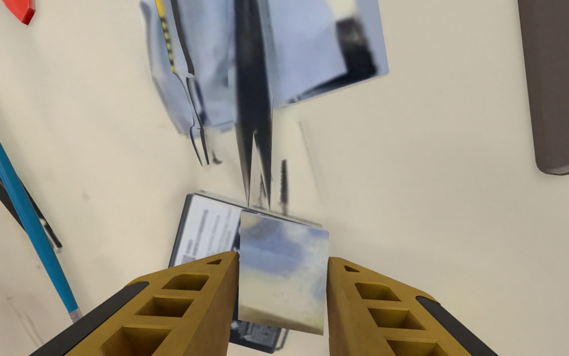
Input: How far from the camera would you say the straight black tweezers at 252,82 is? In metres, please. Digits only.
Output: 0.104
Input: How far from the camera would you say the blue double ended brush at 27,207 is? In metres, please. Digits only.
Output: 0.111
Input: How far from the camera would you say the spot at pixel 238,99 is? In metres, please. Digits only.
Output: 0.105
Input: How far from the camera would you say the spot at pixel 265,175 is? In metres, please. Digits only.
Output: 0.109
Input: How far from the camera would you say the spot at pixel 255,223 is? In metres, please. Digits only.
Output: 0.093
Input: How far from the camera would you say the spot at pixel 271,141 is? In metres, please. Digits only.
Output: 0.107
